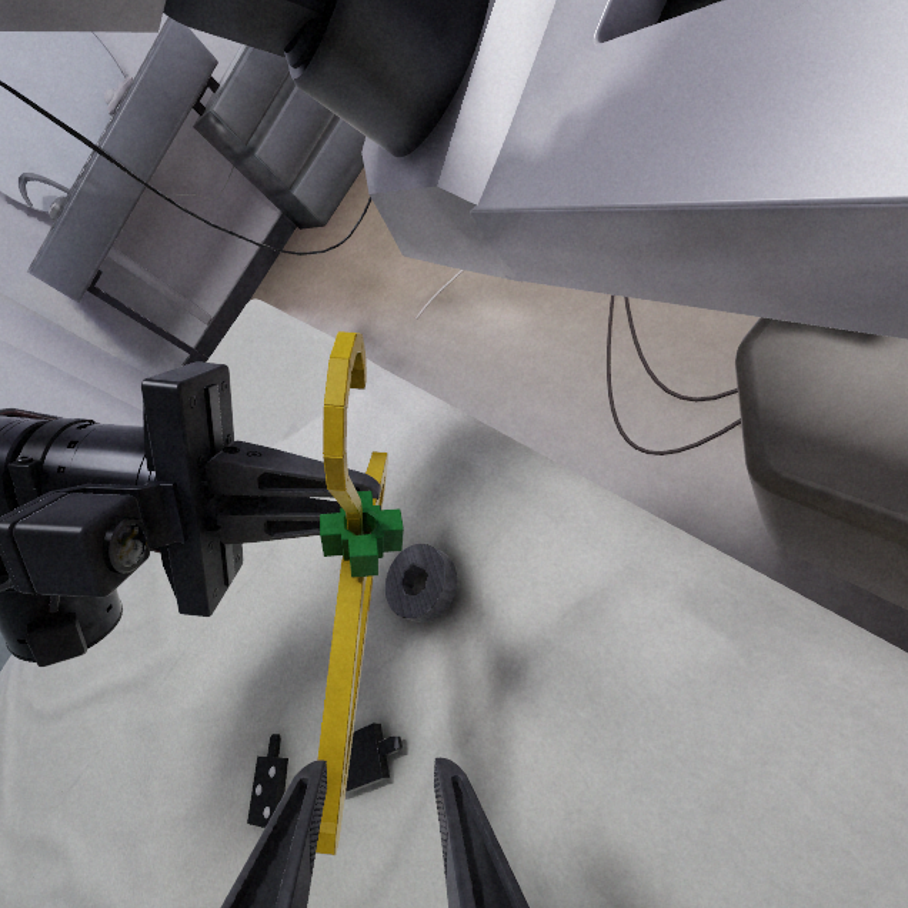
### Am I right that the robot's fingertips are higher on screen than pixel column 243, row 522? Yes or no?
No.

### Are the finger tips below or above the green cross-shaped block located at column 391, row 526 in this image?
Below.

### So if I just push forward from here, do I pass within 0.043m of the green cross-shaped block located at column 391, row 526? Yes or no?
No.

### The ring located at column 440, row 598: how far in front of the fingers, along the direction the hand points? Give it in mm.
About 145mm.

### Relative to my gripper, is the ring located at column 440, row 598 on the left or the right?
Right.

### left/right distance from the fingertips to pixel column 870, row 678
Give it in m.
0.179m right.

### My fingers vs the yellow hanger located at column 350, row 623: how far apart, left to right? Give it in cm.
1.1cm left.

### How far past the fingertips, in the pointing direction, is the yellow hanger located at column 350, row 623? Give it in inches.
About 1.4in.

